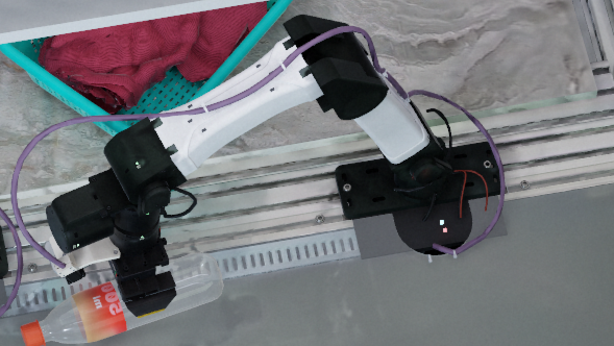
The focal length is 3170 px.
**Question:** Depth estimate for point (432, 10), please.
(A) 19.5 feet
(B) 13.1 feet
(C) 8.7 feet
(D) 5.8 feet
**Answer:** B

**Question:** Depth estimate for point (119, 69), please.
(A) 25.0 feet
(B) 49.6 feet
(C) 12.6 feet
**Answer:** C

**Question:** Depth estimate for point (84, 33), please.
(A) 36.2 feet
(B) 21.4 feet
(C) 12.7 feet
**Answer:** C

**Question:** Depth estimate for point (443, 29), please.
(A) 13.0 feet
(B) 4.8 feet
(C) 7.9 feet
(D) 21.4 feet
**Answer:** A

